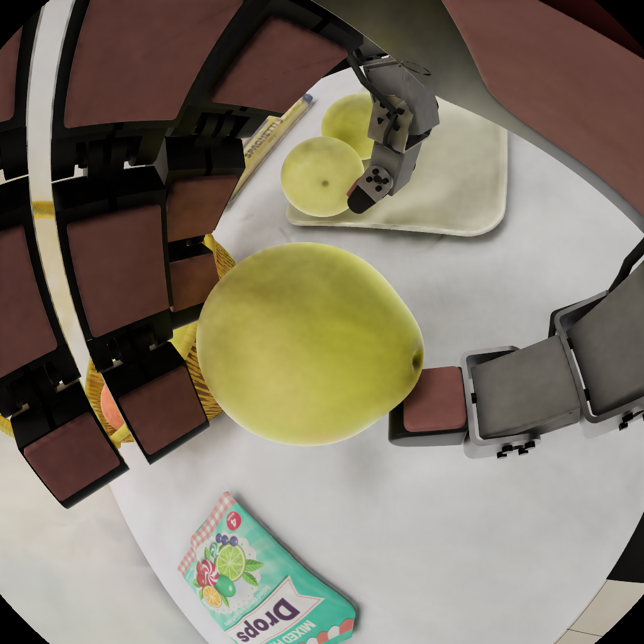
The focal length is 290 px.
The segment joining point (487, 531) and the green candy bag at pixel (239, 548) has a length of 17 cm.
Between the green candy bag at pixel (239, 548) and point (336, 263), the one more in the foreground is point (336, 263).
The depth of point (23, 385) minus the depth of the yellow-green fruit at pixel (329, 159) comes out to -16 cm.
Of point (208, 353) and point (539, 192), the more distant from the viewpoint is point (539, 192).
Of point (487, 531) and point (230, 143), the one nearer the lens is point (230, 143).
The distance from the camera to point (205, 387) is 20 cm.
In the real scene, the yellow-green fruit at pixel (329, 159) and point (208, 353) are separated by 19 cm, point to point.
